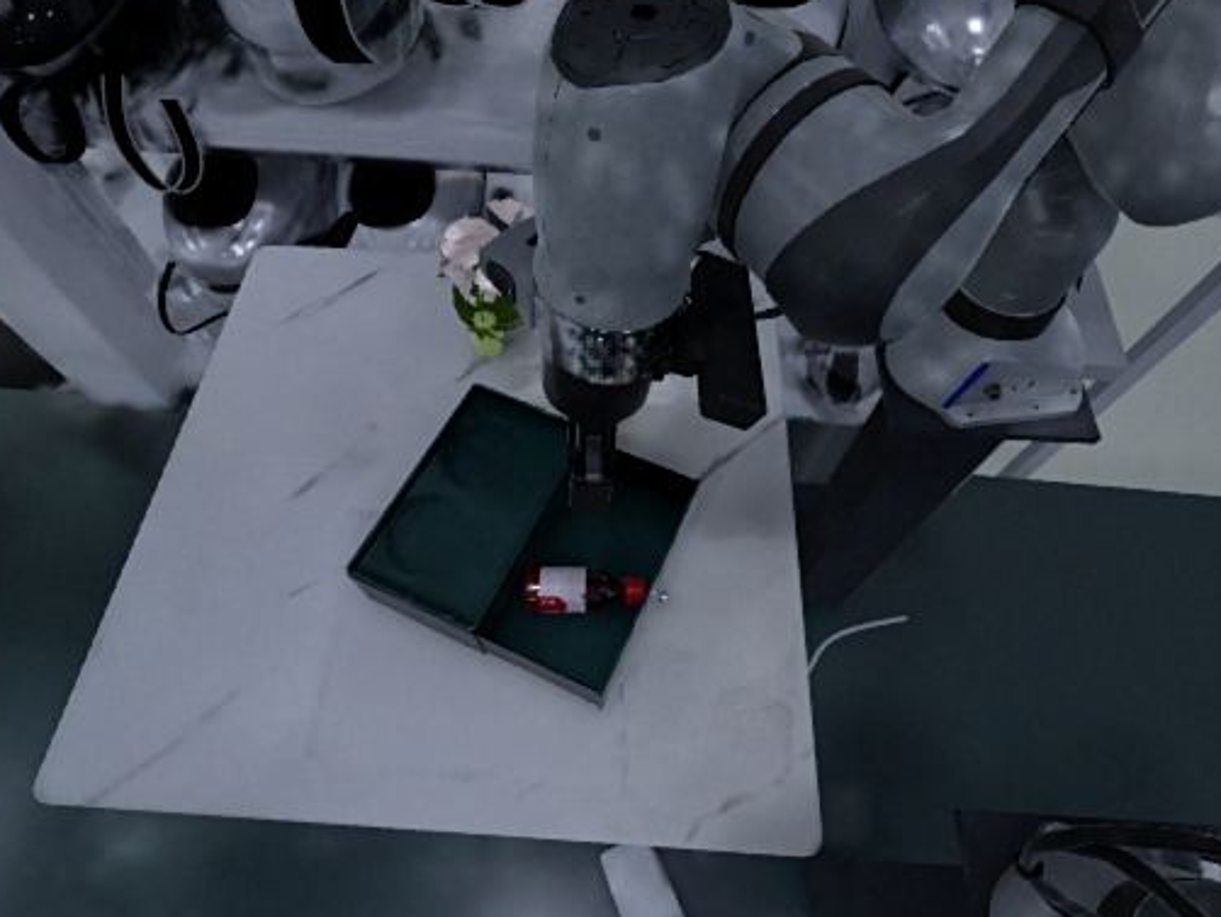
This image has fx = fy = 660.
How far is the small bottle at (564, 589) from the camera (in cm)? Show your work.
Physical size ≈ 9.5 cm
Edge pixels: (525, 589), (624, 589)
Size in pixels = 624 − 525 = 99 px
Distance = focal length × physical size ÷ size in pixels = 660 × 9.5 ÷ 99 = 63.3 cm
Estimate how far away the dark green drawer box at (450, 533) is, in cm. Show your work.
Physical size ≈ 25.3 cm
Edge pixels: (412, 619), (514, 396)
Size in pixels = √((514 − 412)² + (619 − 396)²) = 245 px
Distance = focal length × physical size ÷ size in pixels = 660 × 25.3 ÷ 245 = 68.2 cm
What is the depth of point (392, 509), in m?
0.644
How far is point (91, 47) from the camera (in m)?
1.038
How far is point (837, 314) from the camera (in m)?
0.298
